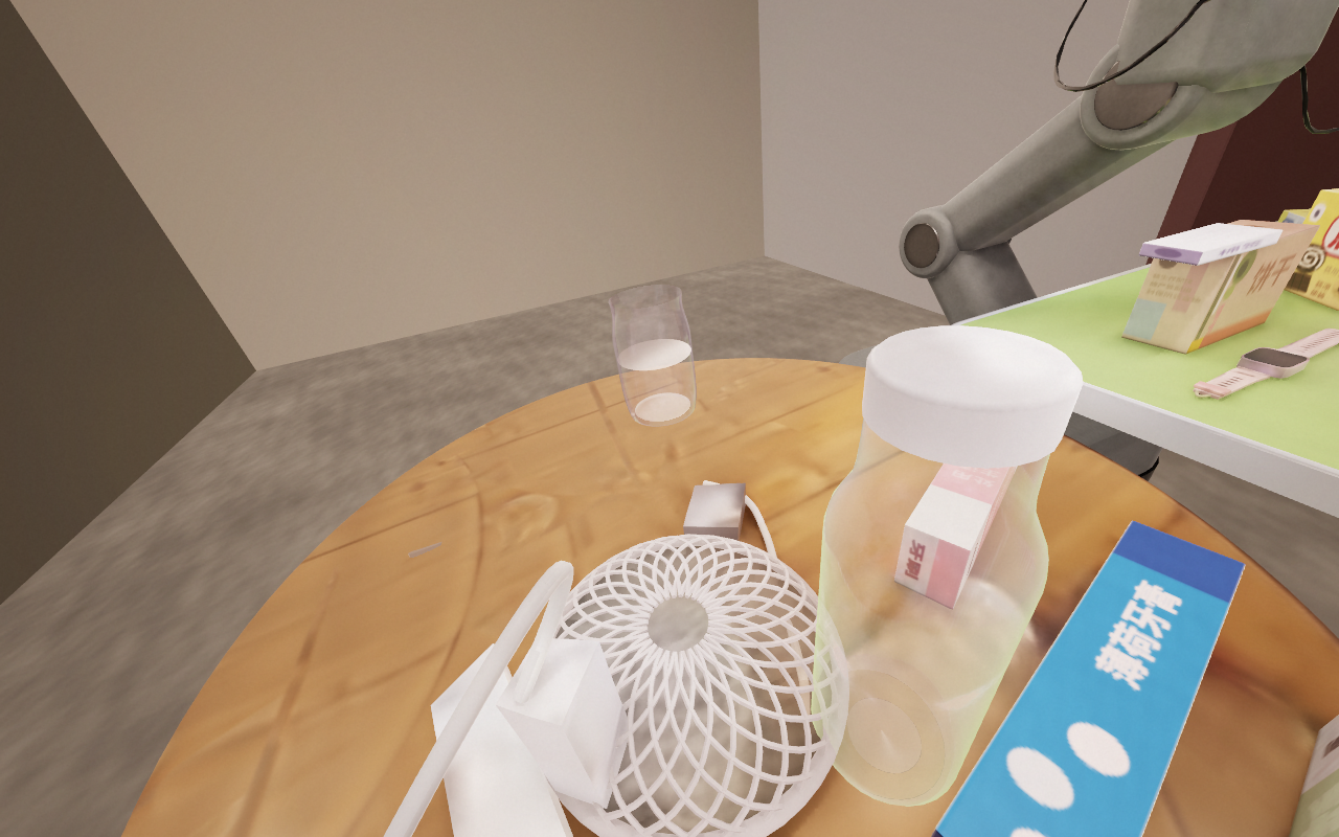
nearest pick (the clear bottle @ <958, 566>, the pink smartwatch @ <1260, 367>) = the clear bottle
breadth of the drinking glass @ <652, 398> = 8.0cm
depth to the blue box @ <1110, 736> = 17.5cm
